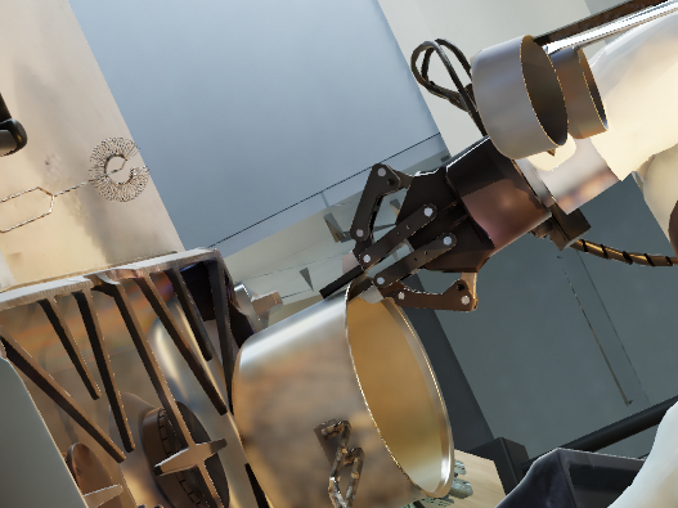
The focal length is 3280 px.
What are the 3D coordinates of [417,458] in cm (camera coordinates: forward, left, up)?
(246.2, -5.9, -15.3)

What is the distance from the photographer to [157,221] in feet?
8.547

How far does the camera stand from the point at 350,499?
7.302 feet

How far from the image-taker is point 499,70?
2055 millimetres

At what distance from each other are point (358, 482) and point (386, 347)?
22.8 cm

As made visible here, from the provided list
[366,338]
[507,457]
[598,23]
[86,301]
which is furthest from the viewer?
[507,457]

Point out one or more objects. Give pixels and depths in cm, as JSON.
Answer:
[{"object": "metal pot", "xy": [306, 390], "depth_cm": 234.2}, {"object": "small silver wire whisk", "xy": [131, 174], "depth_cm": 248.8}]

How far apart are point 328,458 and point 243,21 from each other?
1.466m

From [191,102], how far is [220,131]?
0.160 ft

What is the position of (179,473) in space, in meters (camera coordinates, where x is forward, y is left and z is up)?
(2.407, 0.117, -0.161)

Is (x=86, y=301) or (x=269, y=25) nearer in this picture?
(x=86, y=301)

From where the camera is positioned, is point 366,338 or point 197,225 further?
point 197,225

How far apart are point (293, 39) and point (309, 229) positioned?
312mm

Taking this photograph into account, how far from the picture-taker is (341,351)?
233.9 cm

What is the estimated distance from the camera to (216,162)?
3.765m

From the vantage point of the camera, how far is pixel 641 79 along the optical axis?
91.69 inches

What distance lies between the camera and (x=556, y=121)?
83.08 inches

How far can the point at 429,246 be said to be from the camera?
7.807 ft
